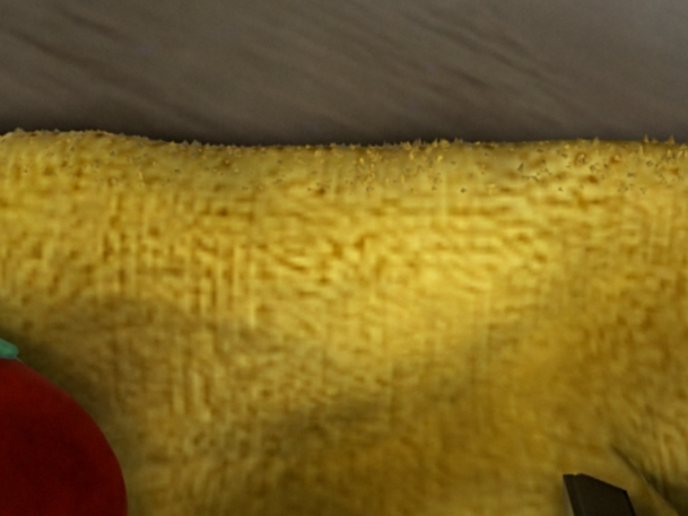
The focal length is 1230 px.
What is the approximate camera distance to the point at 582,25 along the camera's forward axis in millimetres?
176

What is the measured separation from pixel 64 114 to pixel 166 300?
3.6 centimetres

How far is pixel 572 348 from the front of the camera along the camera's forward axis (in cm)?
17.4

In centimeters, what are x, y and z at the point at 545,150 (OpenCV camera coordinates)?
(2.9, -1.6, 17.8)

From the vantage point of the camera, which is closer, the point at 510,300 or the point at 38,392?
the point at 38,392

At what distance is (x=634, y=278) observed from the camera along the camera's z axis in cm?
17.4

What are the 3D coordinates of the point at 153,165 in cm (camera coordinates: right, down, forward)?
(-2.7, -1.3, 17.3)

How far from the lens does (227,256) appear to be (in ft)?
0.554

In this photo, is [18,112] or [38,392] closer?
[38,392]

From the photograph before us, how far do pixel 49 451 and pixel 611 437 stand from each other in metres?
0.072

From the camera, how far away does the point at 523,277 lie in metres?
0.174

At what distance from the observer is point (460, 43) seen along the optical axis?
0.178 metres

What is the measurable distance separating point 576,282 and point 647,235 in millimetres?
12

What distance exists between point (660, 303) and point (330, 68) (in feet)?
0.192

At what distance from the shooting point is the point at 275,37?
180 millimetres

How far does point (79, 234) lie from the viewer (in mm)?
168

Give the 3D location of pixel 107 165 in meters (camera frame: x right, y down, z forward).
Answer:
(-0.033, -0.013, 0.172)

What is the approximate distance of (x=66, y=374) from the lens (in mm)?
175

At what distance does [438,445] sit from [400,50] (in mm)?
57

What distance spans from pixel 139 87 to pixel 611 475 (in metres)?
0.088
